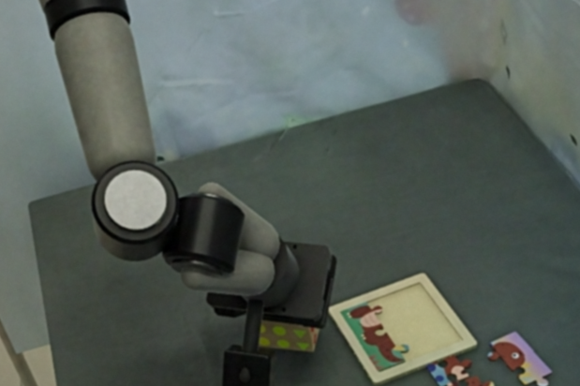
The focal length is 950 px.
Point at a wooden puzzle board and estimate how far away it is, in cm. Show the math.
Location: (434, 335)
Edge pixels: (350, 347), (451, 308)
Span in pixels = sqrt((451 - 350)**2 + (347 - 308)**2) = 108 px
Real span ~ 11.0 cm
Depth = focal length * real span / span in pixels = 950 * 11.0 / 108 = 96.8 cm
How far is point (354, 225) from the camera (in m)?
1.062
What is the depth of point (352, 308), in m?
0.971
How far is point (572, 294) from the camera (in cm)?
94.8
